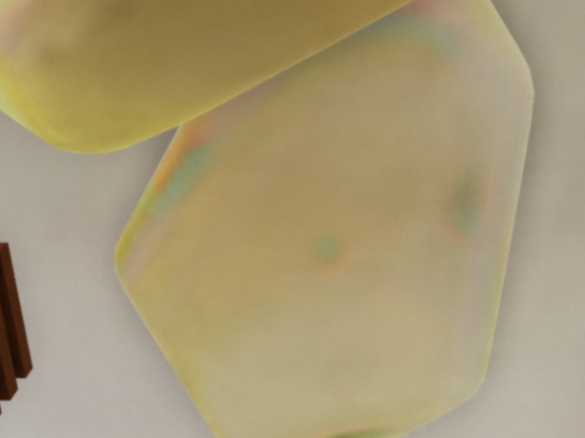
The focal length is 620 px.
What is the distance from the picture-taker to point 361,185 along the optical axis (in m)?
0.066

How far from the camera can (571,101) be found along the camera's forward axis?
0.083 metres

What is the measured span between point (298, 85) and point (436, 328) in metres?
0.033

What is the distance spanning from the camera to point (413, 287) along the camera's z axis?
0.231 ft

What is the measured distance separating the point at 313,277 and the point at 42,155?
1.74 inches

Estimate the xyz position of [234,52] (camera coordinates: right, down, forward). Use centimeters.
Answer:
(-0.4, -1.2, 4.7)

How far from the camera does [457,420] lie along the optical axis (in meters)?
0.103

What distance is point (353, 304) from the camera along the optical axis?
0.234 ft

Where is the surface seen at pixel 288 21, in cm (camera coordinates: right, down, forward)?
(0.0, -1.5, 4.8)

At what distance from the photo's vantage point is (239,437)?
0.271ft

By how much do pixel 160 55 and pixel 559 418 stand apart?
0.303 feet

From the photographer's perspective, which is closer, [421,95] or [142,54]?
[142,54]

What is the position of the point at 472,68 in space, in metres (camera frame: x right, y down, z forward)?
(0.018, -0.015, 0.063)

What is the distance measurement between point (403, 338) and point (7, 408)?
0.070 m

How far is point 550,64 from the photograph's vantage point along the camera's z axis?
3.22 inches

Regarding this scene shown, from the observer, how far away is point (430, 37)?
62mm

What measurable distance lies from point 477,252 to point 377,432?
30 mm

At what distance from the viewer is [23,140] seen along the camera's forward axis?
8.8 cm
